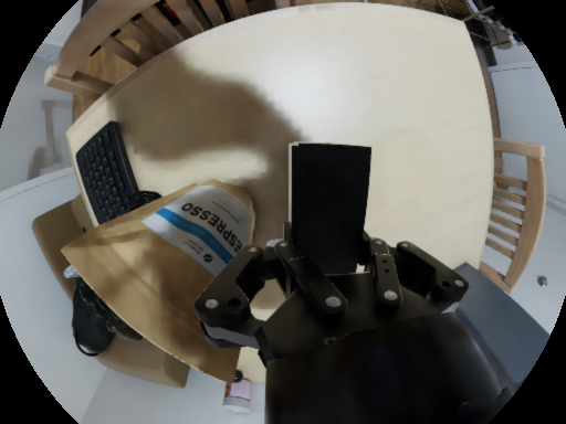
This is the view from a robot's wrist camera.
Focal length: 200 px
**Question:** how far away is the wooden chair @ (501, 277) from the camera in this shot
(Unit: inches) Digits only.
**Answer:** 14.1

**Question:** For this image, determine the depth of the clear jar @ (234, 392). (Unit: inches) Digits only.
**Answer:** 17.1

**Question:** What distance is the spot at pixel (371, 46) from the camera at in inches? Digits only.
**Answer:** 8.3

**Question:** Find the distance between the spot at pixel (153, 105) and the camera. (Unit: inches) Digits only.
**Answer:** 9.3

**Question:** Give the depth of the spot at pixel (91, 87) relative to the camera. (Unit: inches) Digits only.
**Answer:** 8.4

